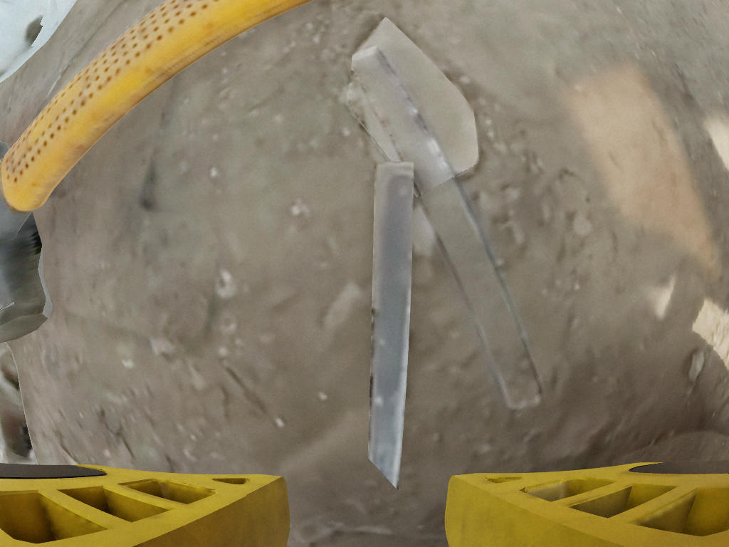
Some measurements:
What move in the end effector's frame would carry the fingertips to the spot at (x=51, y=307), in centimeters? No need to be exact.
14 centimeters left / 3 centimeters up / 5 centimeters forward
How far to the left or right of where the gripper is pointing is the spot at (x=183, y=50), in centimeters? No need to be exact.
6 centimeters left
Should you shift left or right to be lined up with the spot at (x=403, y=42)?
right
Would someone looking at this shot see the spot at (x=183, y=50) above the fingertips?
yep
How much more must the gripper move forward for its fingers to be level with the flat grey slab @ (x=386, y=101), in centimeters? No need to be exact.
4 centimeters
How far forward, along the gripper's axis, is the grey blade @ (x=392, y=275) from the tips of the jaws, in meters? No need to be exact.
0.04 meters
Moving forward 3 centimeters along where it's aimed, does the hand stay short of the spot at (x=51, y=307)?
yep
